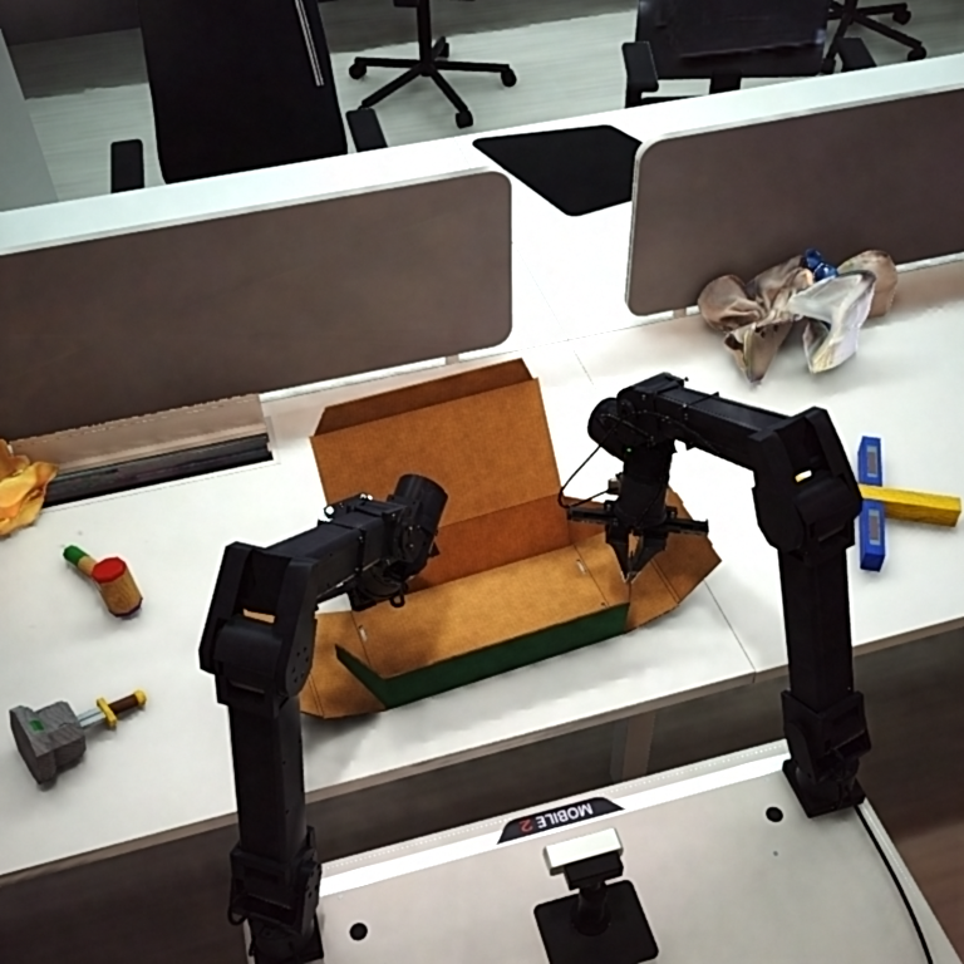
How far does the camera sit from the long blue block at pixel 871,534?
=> 1.48 m.
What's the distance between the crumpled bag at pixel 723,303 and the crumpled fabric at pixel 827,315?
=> 0.17 m.
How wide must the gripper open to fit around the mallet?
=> 0.05 m.
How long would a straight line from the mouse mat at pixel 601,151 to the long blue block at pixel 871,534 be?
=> 1.12 m.
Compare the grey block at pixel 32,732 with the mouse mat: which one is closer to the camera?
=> The grey block.
